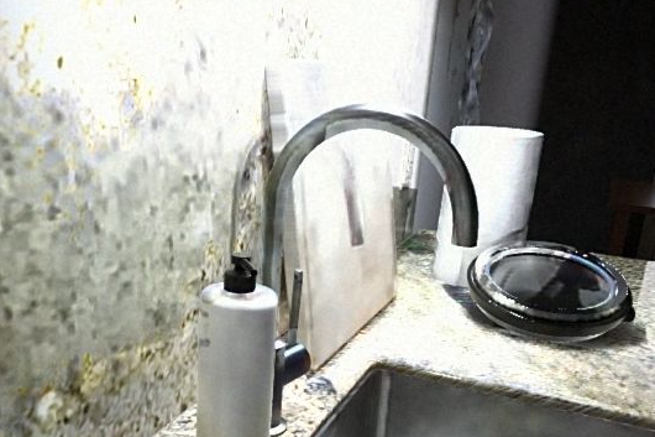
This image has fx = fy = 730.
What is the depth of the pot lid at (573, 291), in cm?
107.7
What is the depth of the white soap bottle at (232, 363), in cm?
68.3
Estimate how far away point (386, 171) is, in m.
1.196
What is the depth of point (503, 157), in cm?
124.9
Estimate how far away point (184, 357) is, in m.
0.804
